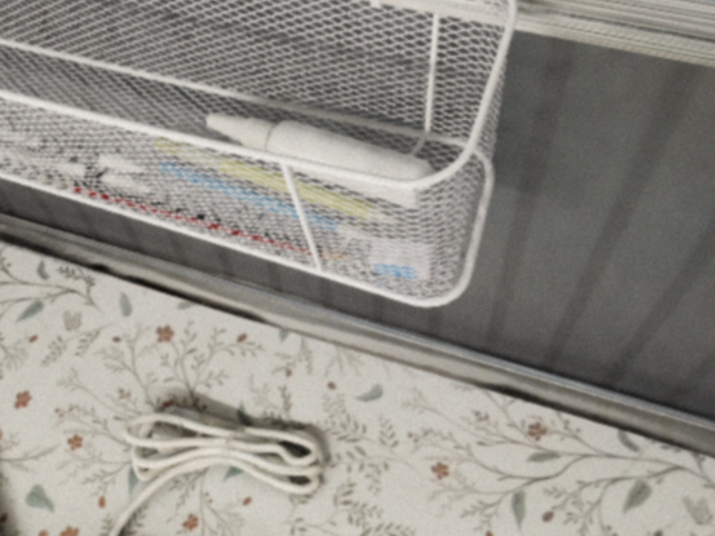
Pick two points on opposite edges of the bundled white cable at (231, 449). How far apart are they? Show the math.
True size ≈ 17.4 cm
Edges: (126, 440), (324, 457)
Size in the image = √((324 - 126)² + (457 - 440)²) = 199 px
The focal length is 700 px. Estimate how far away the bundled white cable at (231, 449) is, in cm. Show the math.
Distance from the camera = focal length × true size / size in the image = 700 × 17.4 / 199 = 61.2 cm
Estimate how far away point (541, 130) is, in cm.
39.4
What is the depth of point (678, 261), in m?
0.459
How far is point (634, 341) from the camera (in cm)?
58.0
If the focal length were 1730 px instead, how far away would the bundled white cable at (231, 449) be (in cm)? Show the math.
Distance from the camera = focal length × true size / size in the image = 1730 × 17.4 / 199 = 151.3 cm
